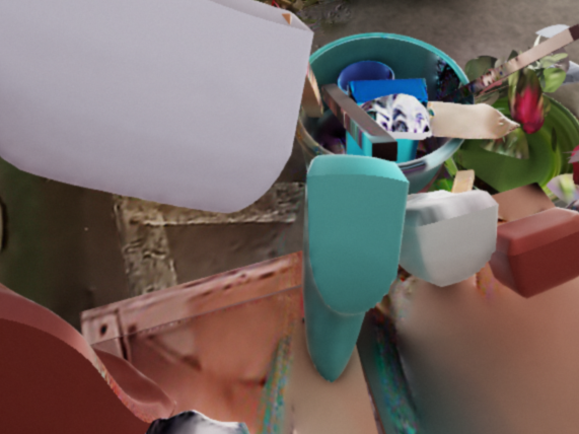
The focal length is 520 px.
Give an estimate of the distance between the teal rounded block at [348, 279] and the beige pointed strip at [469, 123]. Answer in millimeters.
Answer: 362 millimeters
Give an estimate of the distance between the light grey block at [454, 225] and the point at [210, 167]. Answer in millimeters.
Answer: 282 millimeters
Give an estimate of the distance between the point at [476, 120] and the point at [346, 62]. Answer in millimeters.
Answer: 228 millimeters
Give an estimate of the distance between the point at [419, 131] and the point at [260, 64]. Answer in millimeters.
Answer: 341 millimeters
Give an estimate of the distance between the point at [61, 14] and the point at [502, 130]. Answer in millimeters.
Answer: 558 millimeters
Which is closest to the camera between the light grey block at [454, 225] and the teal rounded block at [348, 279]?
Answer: the teal rounded block
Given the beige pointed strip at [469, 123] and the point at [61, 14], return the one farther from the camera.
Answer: the beige pointed strip at [469, 123]
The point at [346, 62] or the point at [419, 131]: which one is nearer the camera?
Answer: the point at [419, 131]
